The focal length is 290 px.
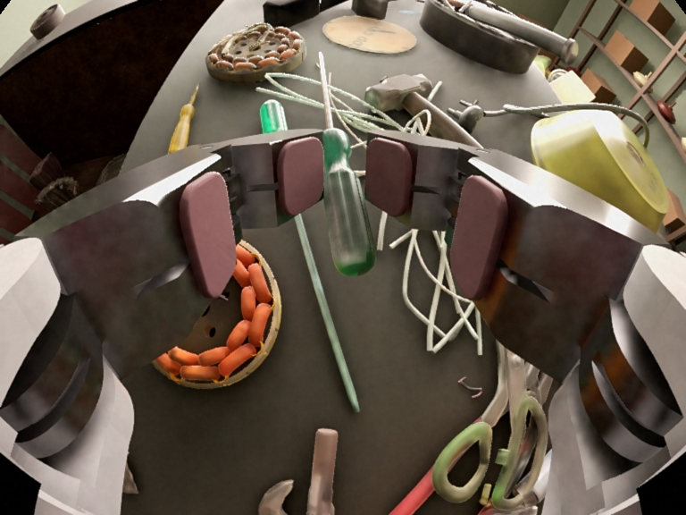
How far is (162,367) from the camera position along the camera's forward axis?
0.526ft

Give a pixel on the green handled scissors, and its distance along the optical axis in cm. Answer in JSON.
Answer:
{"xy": [517, 381], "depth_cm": 17.6}

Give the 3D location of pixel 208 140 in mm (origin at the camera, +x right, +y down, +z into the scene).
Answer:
(-136, -118, 256)

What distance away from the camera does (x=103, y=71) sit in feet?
2.303

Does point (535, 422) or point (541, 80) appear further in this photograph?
point (541, 80)

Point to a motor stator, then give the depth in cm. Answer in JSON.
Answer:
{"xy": [222, 59], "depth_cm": 28.1}

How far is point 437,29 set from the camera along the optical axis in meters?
0.360

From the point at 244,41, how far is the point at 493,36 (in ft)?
1.203

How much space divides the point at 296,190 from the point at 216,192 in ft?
0.158

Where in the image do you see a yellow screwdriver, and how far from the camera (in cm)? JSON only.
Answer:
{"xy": [181, 127], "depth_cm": 24.3}

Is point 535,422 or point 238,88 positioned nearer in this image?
point 535,422

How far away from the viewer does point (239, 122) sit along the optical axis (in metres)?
0.267

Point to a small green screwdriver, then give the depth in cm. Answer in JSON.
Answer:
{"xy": [347, 189], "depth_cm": 13.7}

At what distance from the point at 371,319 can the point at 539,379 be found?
156mm

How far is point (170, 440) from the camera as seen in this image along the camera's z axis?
0.516ft

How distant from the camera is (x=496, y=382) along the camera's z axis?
193 mm

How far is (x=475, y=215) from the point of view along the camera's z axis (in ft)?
0.212

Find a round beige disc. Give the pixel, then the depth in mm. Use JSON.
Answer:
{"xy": [380, 40], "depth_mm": 351}

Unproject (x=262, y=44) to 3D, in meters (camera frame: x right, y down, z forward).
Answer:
(-0.103, -0.271, 0.289)

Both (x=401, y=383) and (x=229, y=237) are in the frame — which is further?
(x=401, y=383)

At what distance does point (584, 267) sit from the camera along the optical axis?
0.040 meters

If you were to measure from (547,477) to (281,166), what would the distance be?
0.278 meters
